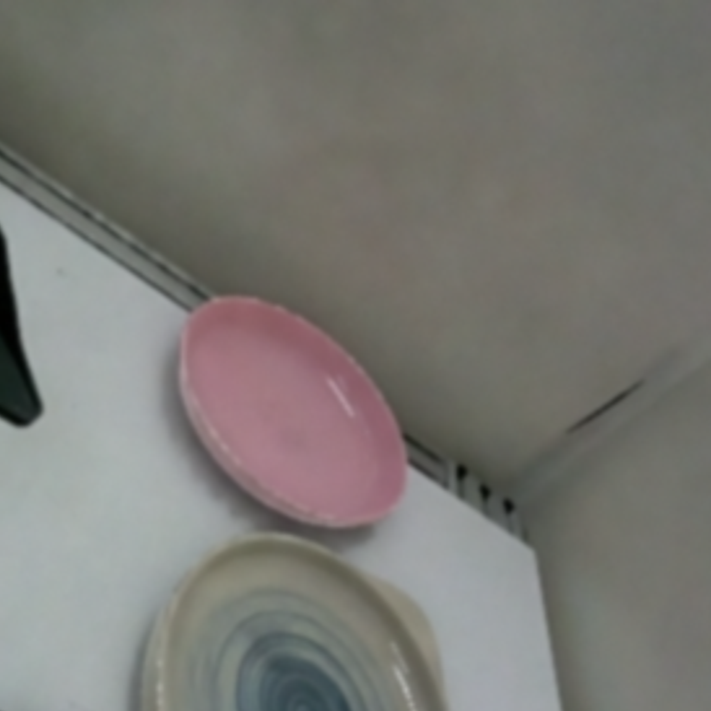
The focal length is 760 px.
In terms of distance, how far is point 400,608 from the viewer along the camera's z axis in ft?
1.546

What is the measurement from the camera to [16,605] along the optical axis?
342 millimetres

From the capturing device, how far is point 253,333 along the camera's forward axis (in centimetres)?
60.1

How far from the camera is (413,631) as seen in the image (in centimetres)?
46.6

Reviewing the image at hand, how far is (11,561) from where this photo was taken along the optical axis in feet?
1.162

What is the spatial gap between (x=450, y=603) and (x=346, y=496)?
107mm

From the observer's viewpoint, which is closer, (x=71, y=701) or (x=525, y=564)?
(x=71, y=701)

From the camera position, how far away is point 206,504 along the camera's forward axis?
462mm

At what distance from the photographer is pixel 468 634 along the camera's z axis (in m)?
0.549

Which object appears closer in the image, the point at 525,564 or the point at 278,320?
the point at 278,320

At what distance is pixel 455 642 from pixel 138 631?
0.243 m

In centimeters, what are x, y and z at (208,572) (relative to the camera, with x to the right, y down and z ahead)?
(-8.0, 11.6, 40.8)

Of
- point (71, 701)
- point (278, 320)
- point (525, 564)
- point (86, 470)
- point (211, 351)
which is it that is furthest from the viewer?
point (525, 564)

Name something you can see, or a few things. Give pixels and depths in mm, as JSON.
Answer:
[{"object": "pink dish", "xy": [291, 432], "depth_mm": 558}]

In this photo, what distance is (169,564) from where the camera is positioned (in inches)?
16.34

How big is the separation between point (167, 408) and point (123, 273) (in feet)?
0.413

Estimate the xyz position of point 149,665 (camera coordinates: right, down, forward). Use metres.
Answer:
(-0.096, 0.142, 0.349)

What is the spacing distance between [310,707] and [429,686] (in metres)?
0.083
